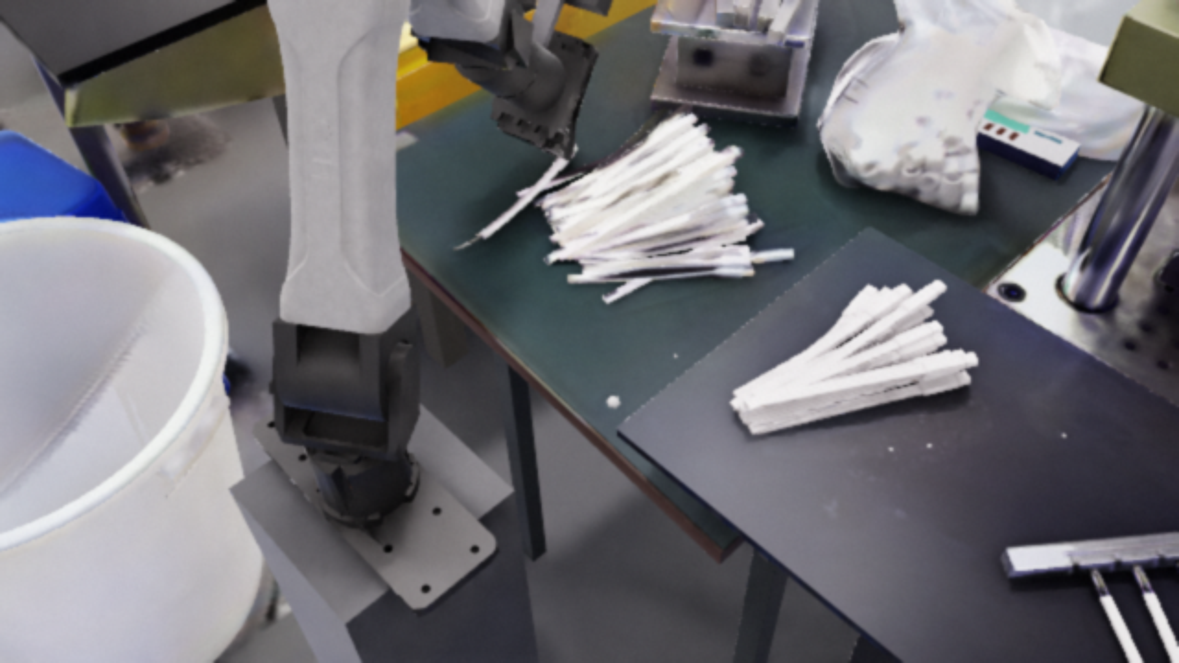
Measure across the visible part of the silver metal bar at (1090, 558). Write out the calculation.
Actual size: about 2.8 cm
Opposite edges: (1088, 539), (1093, 585)
Size in pixels = sqrt((1093 - 1088)^2 + (585 - 539)^2) = 46 px
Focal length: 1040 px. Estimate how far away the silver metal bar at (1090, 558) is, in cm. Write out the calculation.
Depth = focal length * actual size / size in pixels = 1040 * 2.8 / 46 = 63.3 cm
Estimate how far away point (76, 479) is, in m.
1.777
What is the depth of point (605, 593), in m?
1.693
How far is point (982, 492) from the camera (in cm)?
69.9
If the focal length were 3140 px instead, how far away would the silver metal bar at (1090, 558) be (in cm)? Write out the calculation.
Depth = focal length * actual size / size in pixels = 3140 * 2.8 / 46 = 191.1 cm
